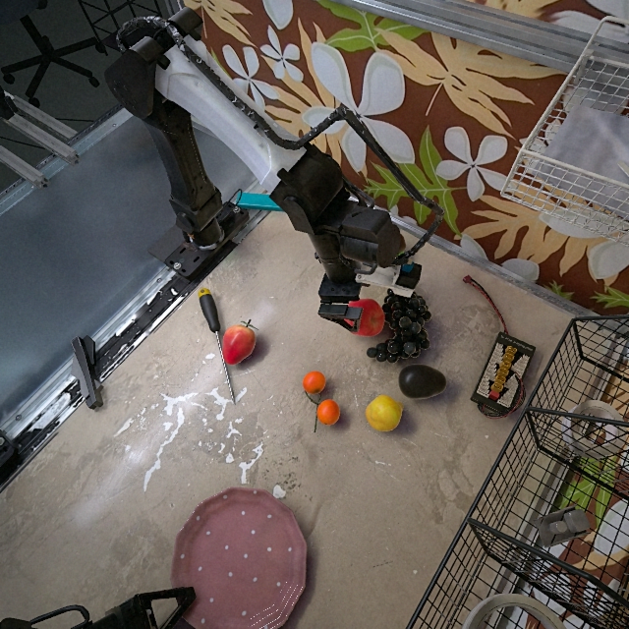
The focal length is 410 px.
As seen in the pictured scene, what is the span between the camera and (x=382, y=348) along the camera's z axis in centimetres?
72.2

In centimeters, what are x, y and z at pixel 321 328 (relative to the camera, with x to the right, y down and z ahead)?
(1.4, 2.7, 77.0)

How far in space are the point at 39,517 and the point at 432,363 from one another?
2.291 ft

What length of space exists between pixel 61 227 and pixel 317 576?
35.21 inches

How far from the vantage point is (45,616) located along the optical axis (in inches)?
19.16

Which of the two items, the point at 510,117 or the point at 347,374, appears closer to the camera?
the point at 510,117

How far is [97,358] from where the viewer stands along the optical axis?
2.547 ft

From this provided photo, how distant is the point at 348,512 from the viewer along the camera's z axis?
623mm

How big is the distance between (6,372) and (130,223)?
0.390m

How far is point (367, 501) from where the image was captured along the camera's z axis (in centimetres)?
62.8

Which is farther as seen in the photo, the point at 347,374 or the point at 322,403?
the point at 347,374

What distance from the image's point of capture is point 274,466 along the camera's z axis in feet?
2.171

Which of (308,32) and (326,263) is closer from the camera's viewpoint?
(326,263)

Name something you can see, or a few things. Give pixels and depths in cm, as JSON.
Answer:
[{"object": "white wire basket", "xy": [585, 55], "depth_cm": 43.6}, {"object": "black fake grapes", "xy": [410, 319], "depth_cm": 69.7}, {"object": "yellow fake lemon", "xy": [386, 421], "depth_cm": 63.9}, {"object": "pink dish", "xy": [212, 551], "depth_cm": 59.1}, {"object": "black power board", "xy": [500, 360], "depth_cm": 69.8}, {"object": "red fake fruit", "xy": [232, 351], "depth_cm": 71.5}]

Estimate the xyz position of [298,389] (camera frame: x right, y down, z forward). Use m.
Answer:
(-0.029, 0.133, 0.718)

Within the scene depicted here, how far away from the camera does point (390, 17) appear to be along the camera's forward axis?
0.547 meters

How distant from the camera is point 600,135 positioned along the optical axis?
476mm

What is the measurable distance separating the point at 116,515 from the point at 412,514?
46.4 cm
